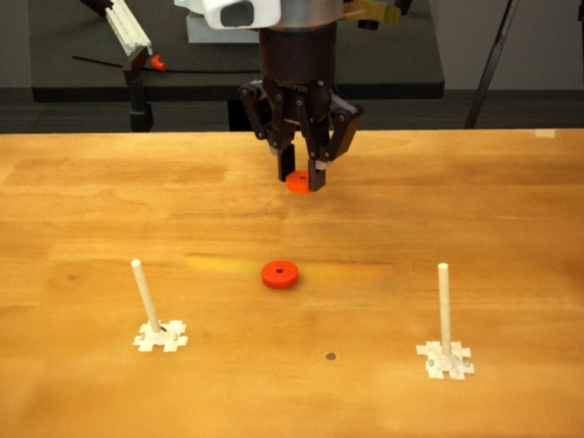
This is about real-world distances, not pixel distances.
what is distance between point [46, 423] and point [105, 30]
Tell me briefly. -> Best guess: 0.91 metres.
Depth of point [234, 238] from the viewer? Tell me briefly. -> About 0.87 metres from the camera.
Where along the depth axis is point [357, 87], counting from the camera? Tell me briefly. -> Depth: 1.17 metres.
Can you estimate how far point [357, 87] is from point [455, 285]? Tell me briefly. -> It comes to 0.46 metres.
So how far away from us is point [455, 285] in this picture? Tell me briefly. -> 0.79 metres.
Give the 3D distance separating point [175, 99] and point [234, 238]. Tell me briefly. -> I'd say 0.39 metres.
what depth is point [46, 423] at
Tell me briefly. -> Depth: 0.66 metres.
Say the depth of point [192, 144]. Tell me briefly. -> Somewhere near 1.07 metres.
